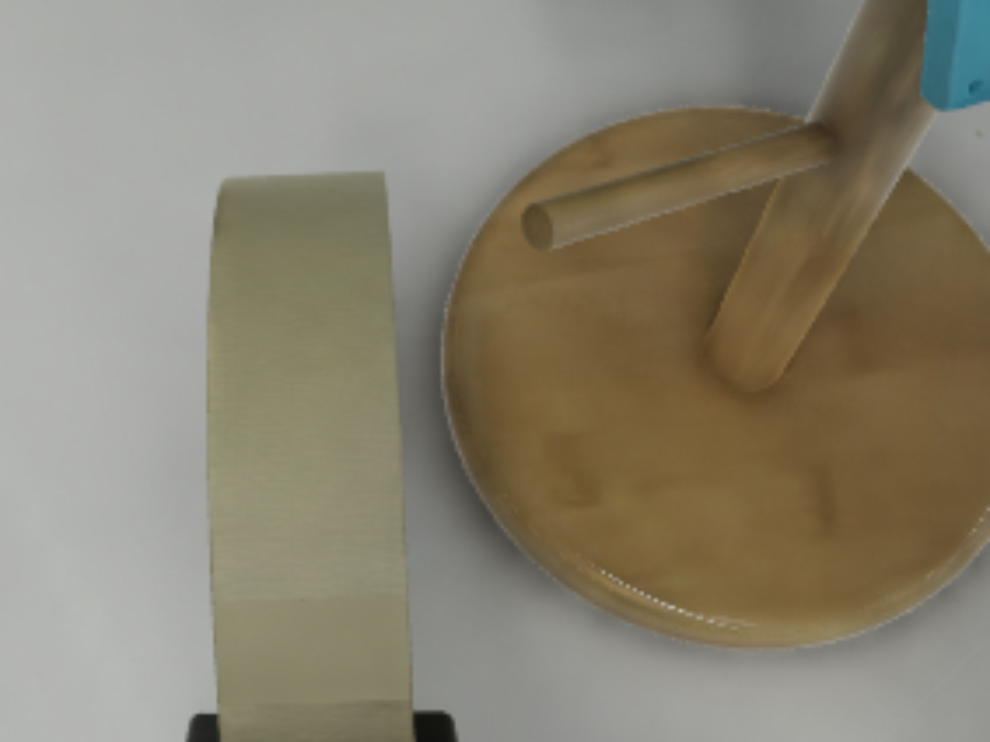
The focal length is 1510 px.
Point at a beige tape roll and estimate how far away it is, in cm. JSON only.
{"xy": [274, 383], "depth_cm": 18.9}
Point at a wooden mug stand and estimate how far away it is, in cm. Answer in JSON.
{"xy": [711, 393], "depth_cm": 41.5}
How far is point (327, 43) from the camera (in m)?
0.477
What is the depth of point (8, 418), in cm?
43.2
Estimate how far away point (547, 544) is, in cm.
40.2
